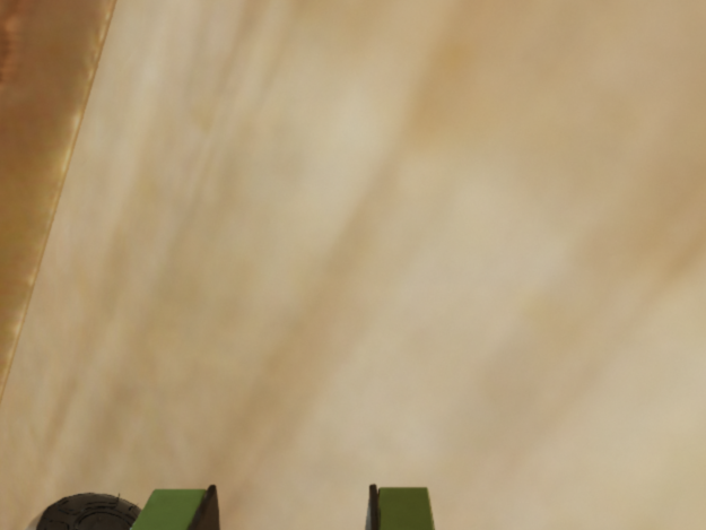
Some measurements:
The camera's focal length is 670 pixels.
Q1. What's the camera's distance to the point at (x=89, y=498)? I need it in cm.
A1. 37.1

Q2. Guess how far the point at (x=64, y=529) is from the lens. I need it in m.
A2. 0.345

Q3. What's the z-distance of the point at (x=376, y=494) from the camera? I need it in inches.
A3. 3.6

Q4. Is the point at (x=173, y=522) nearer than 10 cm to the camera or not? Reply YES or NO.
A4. YES

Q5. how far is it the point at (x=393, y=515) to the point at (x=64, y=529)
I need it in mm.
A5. 316

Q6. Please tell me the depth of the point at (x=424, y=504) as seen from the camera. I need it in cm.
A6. 9.0

